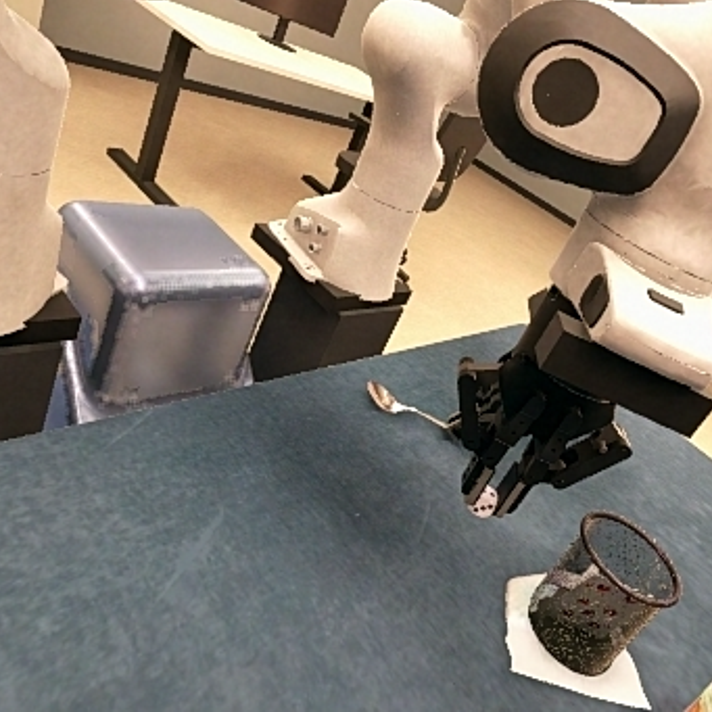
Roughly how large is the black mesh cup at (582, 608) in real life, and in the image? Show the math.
Real span ~ 12.7 cm
Opposite edges: (544, 647), (652, 538)
Span in the image = sqrt((652 - 544)**2 + (647 - 538)**2) = 153 px
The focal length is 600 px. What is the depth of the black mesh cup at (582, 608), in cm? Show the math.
Distance from the camera = focal length * real span / span in the image = 600 * 12.7 / 153 = 49.8 cm
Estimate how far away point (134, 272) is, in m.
0.65
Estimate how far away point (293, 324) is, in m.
0.90
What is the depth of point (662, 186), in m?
0.31
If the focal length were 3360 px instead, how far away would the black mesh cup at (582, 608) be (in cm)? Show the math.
Distance from the camera = focal length * real span / span in the image = 3360 * 12.7 / 153 = 278.9 cm
